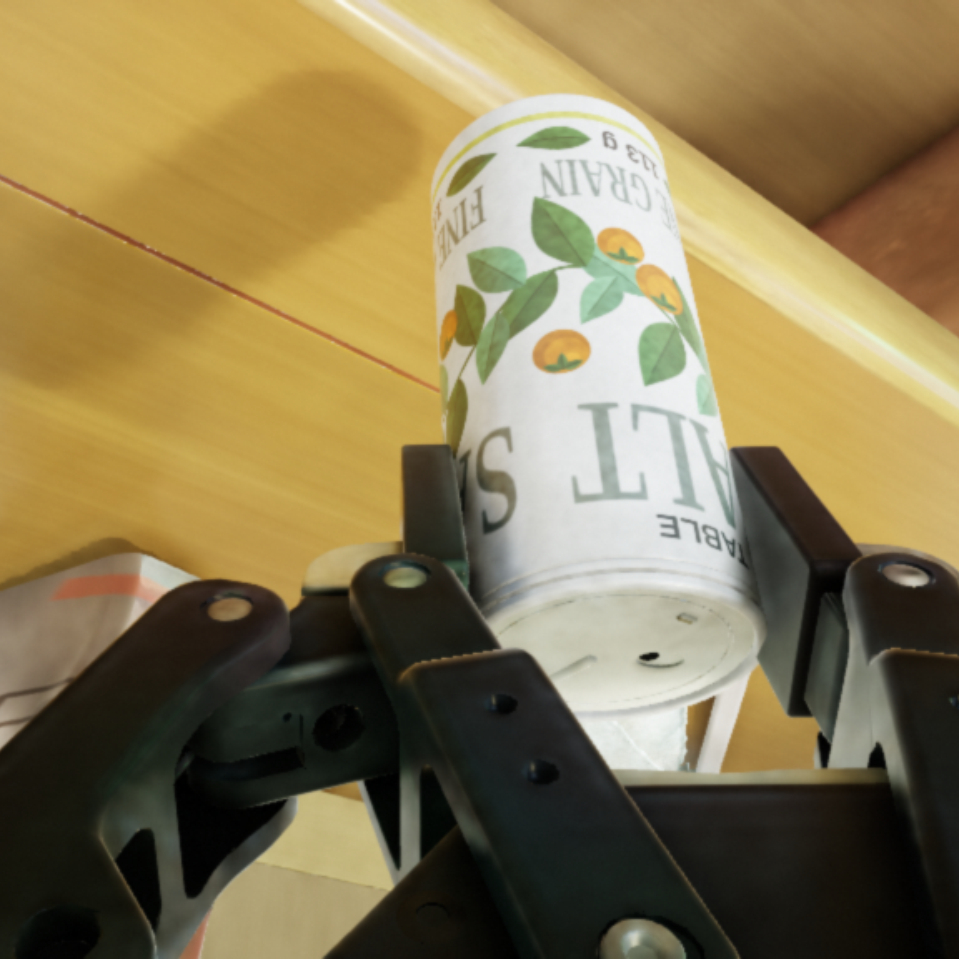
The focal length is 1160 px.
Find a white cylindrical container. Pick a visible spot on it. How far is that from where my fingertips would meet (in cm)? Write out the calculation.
Where the fingertips would meet: pixel (585, 504), depth ≈ 17.0 cm
White cylindrical container: pixel (595, 298), depth ≈ 16.2 cm
Forward = object depth − fingertip depth = 16.2 − 17.0 = -0.8 cm
Right of the fingertips ≈ 0.0 cm
Down from the fingertips ≈ -2.9 cm
Total distance = √(forward² + right² + down²) = √((-0.8)² + 0.0² + (-2.9)²) = 3.0 cm
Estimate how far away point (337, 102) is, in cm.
24.9
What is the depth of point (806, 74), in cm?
53.6
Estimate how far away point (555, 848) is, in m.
0.08
